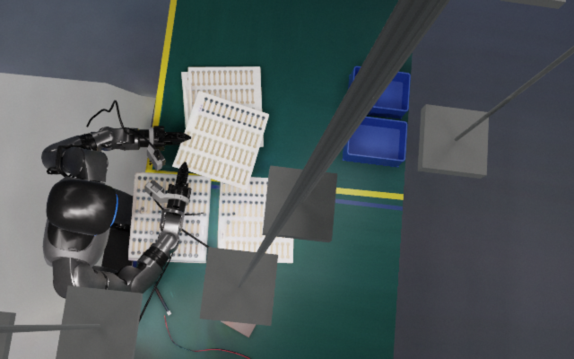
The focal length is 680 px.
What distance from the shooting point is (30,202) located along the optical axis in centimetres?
261.1

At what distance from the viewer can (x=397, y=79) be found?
2.04 m

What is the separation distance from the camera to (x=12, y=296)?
8.309 feet

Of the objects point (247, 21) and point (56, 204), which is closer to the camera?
point (56, 204)

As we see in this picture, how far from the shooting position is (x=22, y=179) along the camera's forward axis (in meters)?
2.63

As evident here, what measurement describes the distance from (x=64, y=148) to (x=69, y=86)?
1.15m

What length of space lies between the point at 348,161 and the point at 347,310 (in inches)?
16.95

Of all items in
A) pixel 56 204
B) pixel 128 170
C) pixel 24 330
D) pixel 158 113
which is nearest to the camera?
pixel 24 330

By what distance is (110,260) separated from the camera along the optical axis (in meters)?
2.59

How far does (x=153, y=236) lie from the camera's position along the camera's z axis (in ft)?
6.15

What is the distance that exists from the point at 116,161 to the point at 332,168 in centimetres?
106.6

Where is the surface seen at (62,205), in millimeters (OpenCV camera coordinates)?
(-455, 54, 1369)

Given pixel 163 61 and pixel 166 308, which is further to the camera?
pixel 163 61

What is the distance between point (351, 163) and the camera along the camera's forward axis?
6.541 feet

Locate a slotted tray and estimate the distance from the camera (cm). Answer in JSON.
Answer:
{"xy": [224, 127], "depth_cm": 191.4}

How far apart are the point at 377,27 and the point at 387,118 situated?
11.62 inches

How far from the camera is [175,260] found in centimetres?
186.5

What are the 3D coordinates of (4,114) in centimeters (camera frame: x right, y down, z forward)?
(-111.4, -25.7, 267.1)
